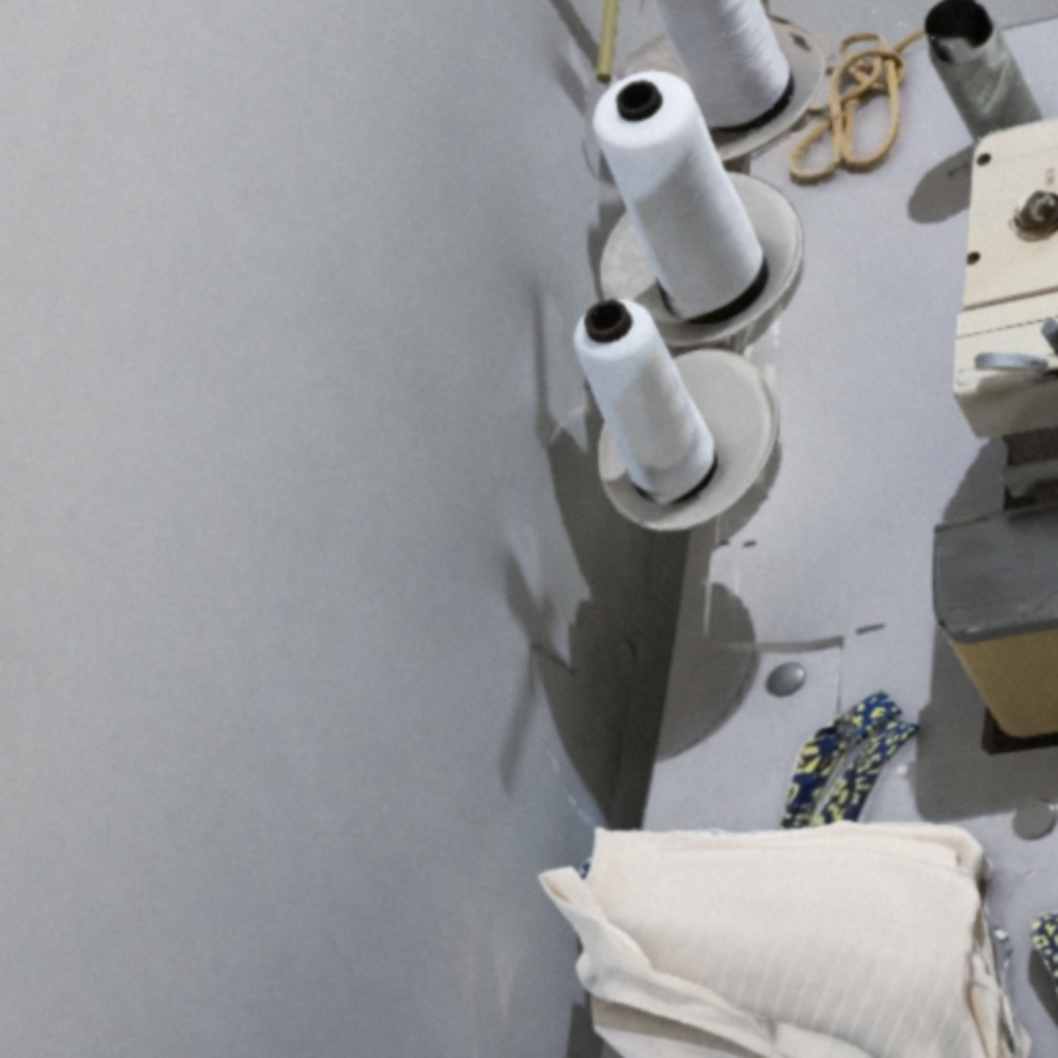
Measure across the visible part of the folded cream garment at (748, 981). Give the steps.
Actual span ~ 21.4 cm
Opposite edges: (580, 981), (1004, 981)
Apparent span = 1004 - 580 = 424 px
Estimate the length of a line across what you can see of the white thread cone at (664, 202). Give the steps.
Actual span ~ 5.9 cm
Opposite edges: (629, 217), (727, 178)
Apparent span = sqrt((727 - 629)**2 + (217 - 178)**2) = 105 px
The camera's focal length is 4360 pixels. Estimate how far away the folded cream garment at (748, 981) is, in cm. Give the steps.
Depth = focal length * actual span / apparent span = 4360 * 21.4 / 424 = 220.1 cm
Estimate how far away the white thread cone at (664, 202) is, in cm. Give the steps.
Depth = focal length * actual span / apparent span = 4360 * 5.9 / 105 = 245.0 cm
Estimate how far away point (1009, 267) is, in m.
2.295
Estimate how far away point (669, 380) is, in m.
2.346
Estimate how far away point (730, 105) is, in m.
2.565
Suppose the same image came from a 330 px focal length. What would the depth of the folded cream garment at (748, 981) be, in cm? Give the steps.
Depth = focal length * actual span / apparent span = 330 * 21.4 / 424 = 16.7 cm
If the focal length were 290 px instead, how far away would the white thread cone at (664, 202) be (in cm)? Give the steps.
Depth = focal length * actual span / apparent span = 290 * 5.9 / 105 = 16.3 cm
